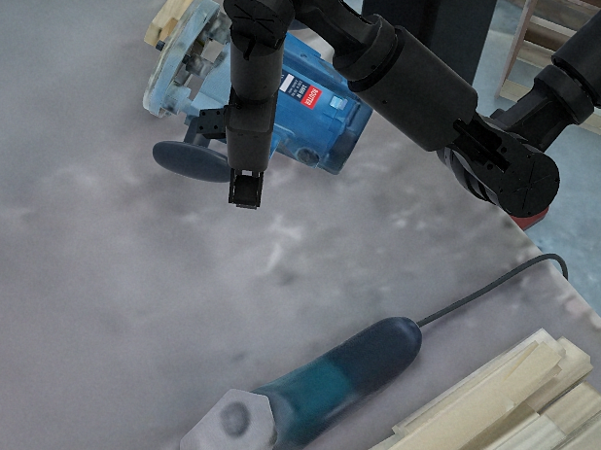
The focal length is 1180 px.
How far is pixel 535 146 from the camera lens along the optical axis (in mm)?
1138

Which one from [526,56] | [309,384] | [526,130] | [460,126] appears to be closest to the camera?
[460,126]

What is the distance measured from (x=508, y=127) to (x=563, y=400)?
33.1 centimetres

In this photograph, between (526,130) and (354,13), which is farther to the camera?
(526,130)

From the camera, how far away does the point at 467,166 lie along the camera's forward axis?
3.585ft

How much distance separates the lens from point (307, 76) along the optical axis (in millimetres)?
1426

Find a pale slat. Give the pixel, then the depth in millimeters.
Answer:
(463, 426), 1230 millimeters

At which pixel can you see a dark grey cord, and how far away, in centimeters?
[472, 295], 138.1 centimeters

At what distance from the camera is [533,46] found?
2529mm

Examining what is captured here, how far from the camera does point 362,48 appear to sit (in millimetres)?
998

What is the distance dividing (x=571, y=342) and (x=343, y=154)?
1.120 ft

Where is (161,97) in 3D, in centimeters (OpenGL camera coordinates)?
(-16.3, 15.0, -139.2)

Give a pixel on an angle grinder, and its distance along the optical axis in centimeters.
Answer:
(265, 424), 120.3 centimeters

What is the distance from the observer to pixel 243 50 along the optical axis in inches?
39.13

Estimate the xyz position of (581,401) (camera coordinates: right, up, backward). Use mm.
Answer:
(305, -193, -1285)

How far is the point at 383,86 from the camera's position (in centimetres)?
100.7

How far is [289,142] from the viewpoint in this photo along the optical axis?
141.1 cm

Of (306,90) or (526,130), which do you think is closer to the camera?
(526,130)

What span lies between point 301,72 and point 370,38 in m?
0.432

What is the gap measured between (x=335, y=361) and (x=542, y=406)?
0.232 m
